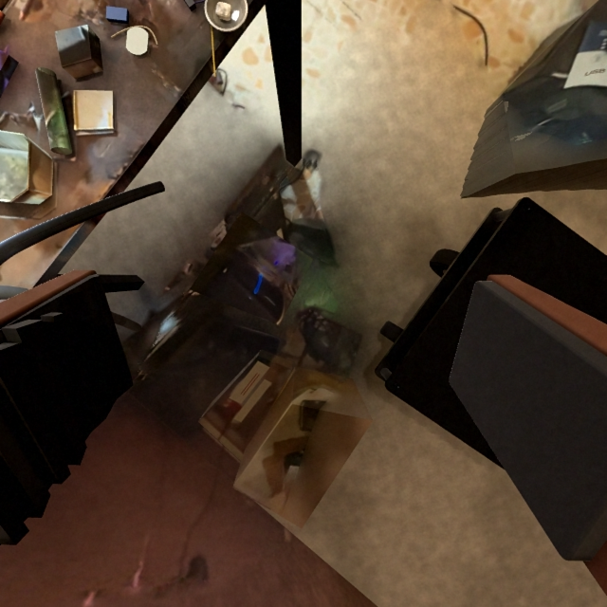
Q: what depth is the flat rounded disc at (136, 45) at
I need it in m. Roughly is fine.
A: 0.28
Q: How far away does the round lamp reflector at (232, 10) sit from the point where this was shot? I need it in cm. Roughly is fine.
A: 28
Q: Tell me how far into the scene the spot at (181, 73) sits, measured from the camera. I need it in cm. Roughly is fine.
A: 29
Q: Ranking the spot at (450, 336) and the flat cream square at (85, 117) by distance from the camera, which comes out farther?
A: spot at (450, 336)
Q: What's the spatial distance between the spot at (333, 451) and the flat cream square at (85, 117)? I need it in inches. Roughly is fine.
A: 28
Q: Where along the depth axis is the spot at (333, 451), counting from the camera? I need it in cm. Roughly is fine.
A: 71
